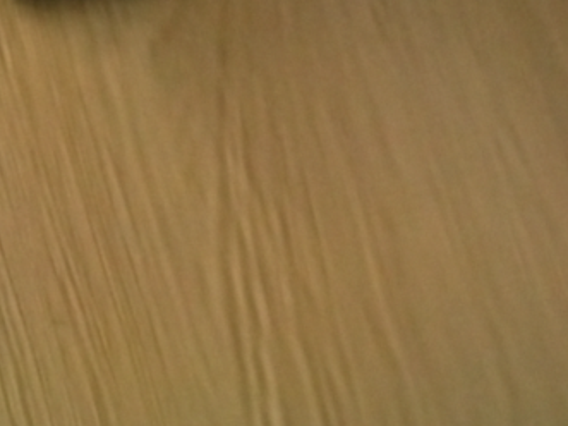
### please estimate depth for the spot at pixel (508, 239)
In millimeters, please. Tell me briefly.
Roughly 495 millimeters from the viewpoint.

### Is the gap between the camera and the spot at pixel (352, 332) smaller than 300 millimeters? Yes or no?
no

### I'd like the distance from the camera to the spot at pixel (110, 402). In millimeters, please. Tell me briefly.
Roughly 472 millimeters from the viewpoint.

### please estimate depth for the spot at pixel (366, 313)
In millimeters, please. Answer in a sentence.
Its depth is about 484 millimeters.

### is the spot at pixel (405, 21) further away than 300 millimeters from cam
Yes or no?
yes

